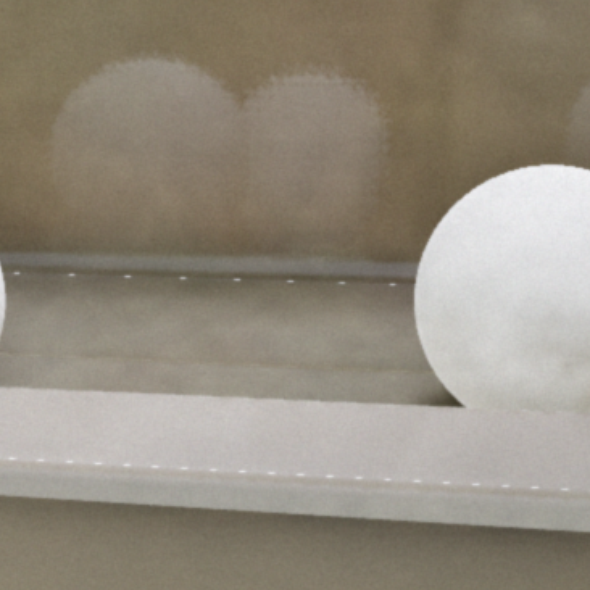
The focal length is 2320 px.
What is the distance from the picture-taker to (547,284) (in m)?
0.327

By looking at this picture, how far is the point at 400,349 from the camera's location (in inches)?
15.09

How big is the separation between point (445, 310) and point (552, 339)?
0.017m

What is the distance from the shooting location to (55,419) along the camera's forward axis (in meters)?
0.198

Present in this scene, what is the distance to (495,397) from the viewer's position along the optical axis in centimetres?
33.5

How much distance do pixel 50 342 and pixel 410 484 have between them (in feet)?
0.746

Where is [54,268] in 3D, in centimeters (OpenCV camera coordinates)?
(-4.4, -0.5, 42.7)

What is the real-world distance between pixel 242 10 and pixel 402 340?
6.5 centimetres

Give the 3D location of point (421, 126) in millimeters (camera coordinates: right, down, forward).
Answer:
(22, -29, 398)

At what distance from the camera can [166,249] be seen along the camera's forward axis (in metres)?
0.421

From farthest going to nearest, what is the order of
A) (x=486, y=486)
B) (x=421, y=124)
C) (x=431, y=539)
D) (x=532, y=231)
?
(x=421, y=124)
(x=532, y=231)
(x=431, y=539)
(x=486, y=486)

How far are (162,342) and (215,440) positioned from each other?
0.206 metres

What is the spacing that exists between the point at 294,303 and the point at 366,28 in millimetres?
49

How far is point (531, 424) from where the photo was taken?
0.187m

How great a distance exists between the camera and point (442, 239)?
13.36 inches

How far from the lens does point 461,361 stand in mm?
335

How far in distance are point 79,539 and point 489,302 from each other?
0.415 feet

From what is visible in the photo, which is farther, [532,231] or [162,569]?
[532,231]

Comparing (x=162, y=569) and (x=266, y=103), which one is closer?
(x=162, y=569)

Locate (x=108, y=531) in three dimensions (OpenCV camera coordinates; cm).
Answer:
(-1.7, 2.2, 21.2)

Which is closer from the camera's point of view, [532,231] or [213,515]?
[213,515]

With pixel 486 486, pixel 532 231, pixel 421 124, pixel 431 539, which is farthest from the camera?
pixel 421 124

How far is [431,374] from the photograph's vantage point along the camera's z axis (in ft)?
1.220
